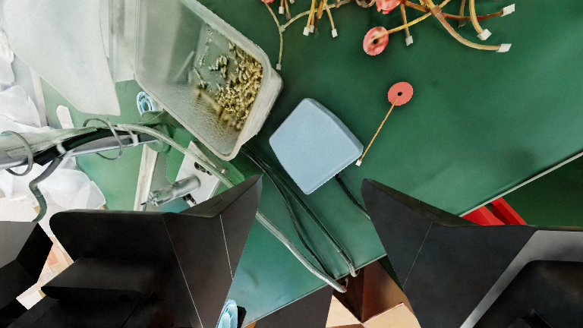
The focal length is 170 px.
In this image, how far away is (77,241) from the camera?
4.2 centimetres

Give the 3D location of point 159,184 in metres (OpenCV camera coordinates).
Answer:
(-0.311, 0.049, 0.396)

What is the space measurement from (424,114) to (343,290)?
0.244 meters

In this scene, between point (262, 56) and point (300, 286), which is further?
point (300, 286)

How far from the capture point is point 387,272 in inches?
39.51

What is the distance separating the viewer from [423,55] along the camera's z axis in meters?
0.144

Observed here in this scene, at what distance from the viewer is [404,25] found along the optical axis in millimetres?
131

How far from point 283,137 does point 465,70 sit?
0.167 meters

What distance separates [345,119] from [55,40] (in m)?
0.352

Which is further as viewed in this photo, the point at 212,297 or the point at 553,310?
the point at 212,297

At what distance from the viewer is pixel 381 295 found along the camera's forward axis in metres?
0.833

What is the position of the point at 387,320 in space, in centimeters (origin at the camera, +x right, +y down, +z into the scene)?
(36.1, 58.6, 63.4)

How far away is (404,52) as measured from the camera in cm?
14.9

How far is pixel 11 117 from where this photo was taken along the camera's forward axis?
0.558 metres

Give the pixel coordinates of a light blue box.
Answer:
(321, 152)

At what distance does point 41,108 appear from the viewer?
57.1 cm

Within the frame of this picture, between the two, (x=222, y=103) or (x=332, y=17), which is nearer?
(x=332, y=17)

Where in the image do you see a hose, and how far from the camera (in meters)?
(272,228), 0.192 meters

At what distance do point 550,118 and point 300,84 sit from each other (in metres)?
0.203
